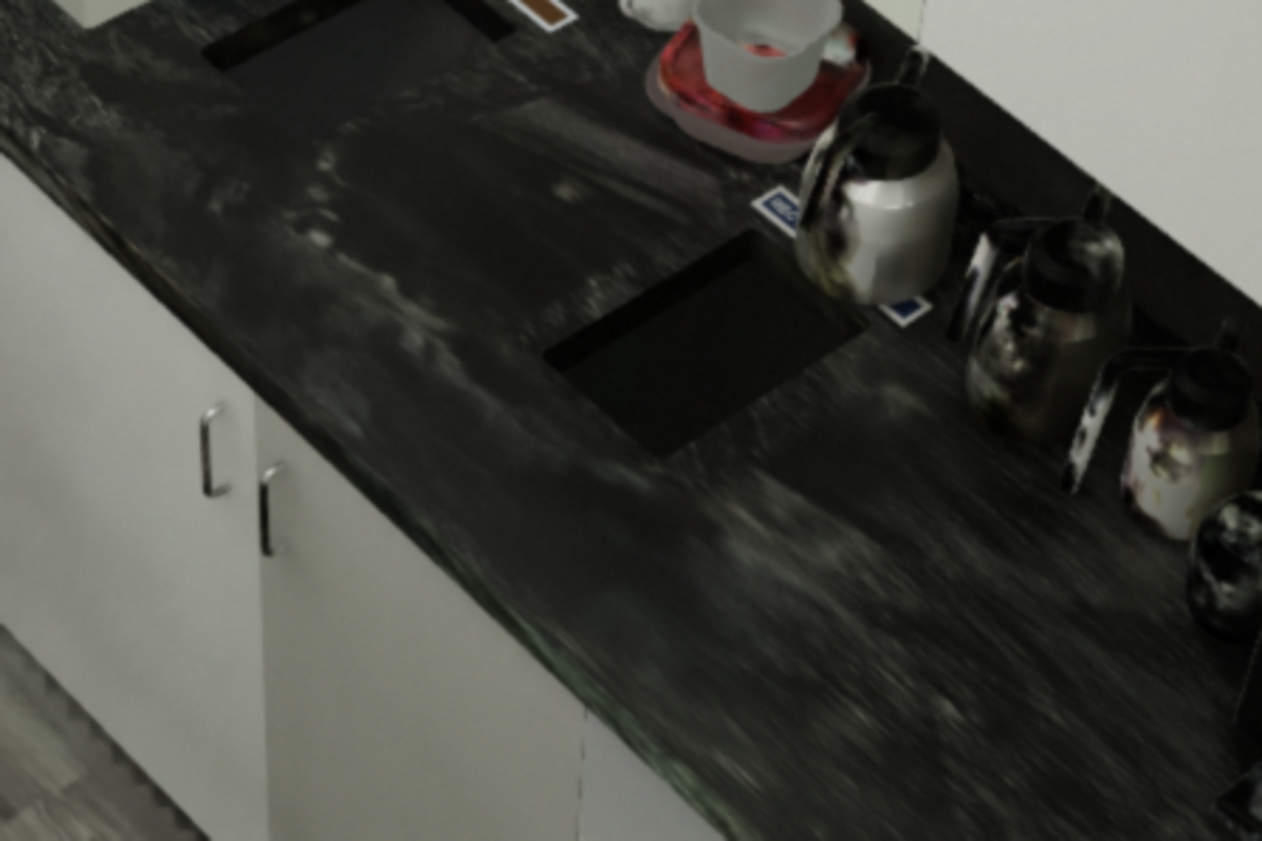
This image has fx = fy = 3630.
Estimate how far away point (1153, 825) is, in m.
2.643
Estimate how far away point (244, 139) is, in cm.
302.6
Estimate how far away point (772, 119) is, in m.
3.038
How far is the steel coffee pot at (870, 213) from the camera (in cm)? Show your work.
True size ≈ 18.6 cm
Opposite edges: (866, 304), (892, 82)
Size in pixels = √((892 − 866)² + (304 − 82)²) = 224 px
Depth = focal length × true size ÷ size in pixels = 3630 × 18.6 ÷ 224 = 301.4 cm
